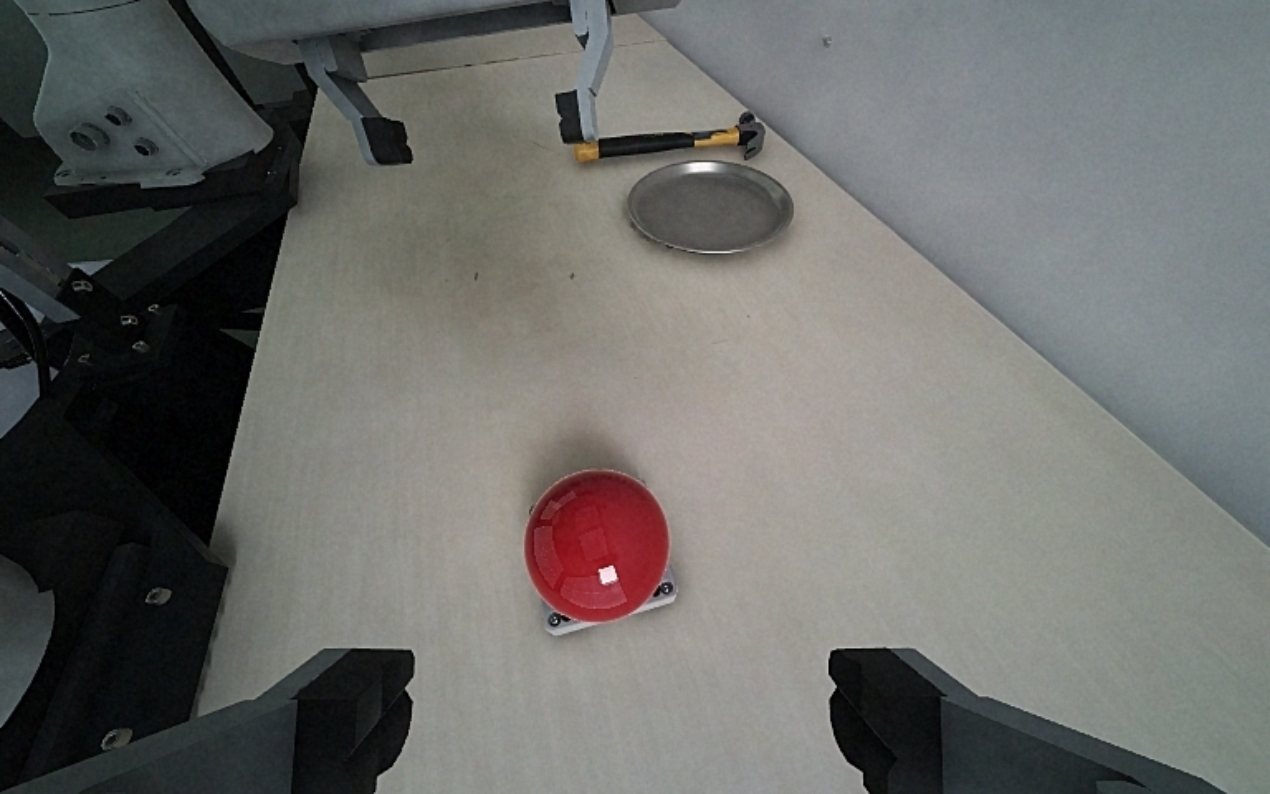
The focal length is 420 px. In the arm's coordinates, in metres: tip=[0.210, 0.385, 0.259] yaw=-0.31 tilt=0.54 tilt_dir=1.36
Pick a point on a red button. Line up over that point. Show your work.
Red button: at (569, 559)
Where the gripper would land: (638, 691)
Gap right in the image ≈ -0.035 m
Gap up in the image ≈ 0.058 m
Image right, in the arm's axes = (cos(yaw), sin(yaw)) = (cos(-0.31), sin(-0.31)) = (0.952, -0.305)
Image up, in the arm's axes = (-sin(yaw), cos(yaw)) = (0.305, 0.952)
Move = gap right × image right + gap up × image up = -0.035 × (0.952, -0.305) + 0.058 × (0.305, 0.952) = (-0.016, 0.066) m
Target = tip + move = (0.210, 0.385) + (-0.016, 0.066) = (0.194, 0.451) m
Length of the move = √((-0.016)² + 0.066²) = 0.068 m
Lined up before the move (within 0.02 m)? 0.068 ≥ 0.02, so no
